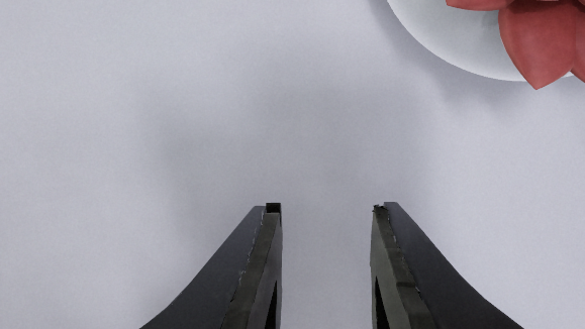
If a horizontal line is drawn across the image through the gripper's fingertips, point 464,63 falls above it.
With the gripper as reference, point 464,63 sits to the right.
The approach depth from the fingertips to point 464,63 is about 1.8 cm.
